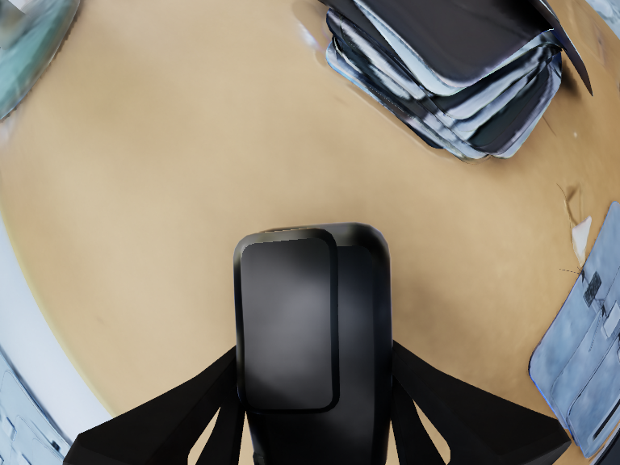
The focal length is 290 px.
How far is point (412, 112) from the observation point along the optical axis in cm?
16.6

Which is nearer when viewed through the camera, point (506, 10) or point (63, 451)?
point (506, 10)

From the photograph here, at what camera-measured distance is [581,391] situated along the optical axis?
0.148m

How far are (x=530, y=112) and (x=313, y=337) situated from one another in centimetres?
19.4

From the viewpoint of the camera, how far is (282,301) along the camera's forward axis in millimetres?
91

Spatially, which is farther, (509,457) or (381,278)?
(381,278)

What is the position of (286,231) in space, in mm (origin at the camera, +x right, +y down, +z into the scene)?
(-8, 0, 94)

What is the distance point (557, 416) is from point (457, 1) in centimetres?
32.7

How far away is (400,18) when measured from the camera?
13.6cm

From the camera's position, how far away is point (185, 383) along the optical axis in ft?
0.222

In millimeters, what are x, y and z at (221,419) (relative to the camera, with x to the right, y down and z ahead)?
(-31, 66, 85)

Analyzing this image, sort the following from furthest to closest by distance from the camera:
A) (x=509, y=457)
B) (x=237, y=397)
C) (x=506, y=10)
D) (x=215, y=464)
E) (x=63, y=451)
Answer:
(x=63, y=451), (x=506, y=10), (x=237, y=397), (x=215, y=464), (x=509, y=457)

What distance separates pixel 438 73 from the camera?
0.139m

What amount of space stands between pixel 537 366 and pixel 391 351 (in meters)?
0.168

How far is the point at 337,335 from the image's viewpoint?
0.297 feet

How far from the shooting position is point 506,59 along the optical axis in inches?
4.90

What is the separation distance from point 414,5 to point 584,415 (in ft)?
1.201
